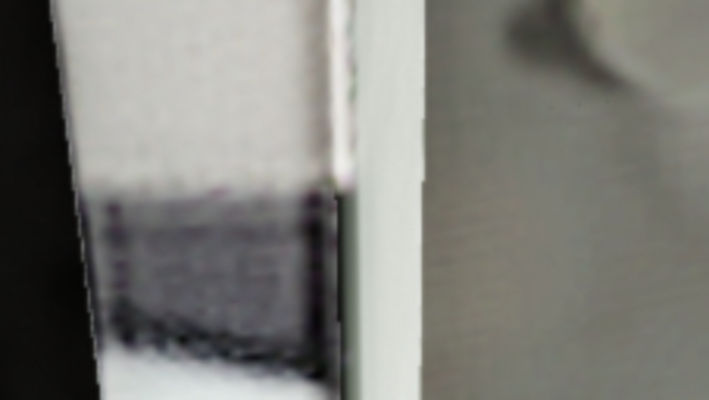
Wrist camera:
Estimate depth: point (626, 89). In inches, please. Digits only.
4.7

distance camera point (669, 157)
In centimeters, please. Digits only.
12.3

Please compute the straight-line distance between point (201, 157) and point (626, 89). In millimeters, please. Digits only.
40

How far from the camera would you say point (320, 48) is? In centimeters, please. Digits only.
9.1

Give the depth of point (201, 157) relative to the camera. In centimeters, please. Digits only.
9.3

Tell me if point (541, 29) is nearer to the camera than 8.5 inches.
yes

